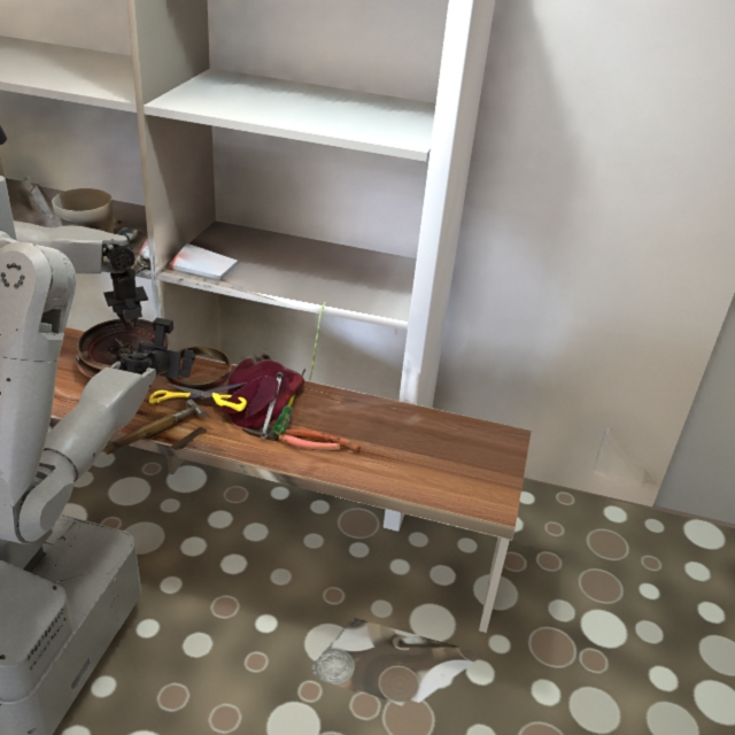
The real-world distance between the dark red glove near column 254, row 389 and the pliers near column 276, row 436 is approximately 0.16 m.
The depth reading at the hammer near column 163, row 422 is 1.98 m.
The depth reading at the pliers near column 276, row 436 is 1.98 m.
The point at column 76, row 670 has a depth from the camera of 1.84 m.
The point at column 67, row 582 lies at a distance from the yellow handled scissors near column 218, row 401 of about 0.55 m.
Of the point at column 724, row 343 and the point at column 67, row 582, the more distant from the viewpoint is the point at column 724, row 343.
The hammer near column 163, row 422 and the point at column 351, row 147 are 0.80 m apart.
